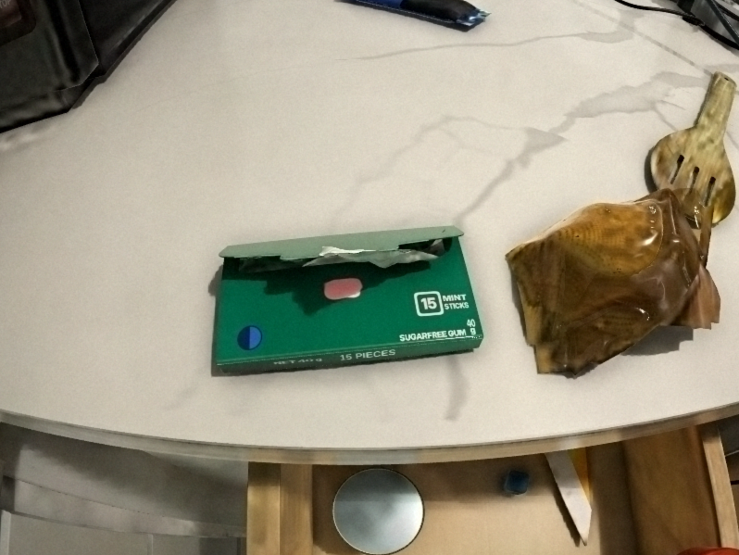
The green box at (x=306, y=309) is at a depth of 0.140m.
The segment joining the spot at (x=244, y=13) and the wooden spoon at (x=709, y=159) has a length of 0.400m.
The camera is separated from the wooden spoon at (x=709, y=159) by 0.203m.
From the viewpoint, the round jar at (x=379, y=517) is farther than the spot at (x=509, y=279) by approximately 0.066m.
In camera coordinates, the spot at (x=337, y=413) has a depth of 0.133m.
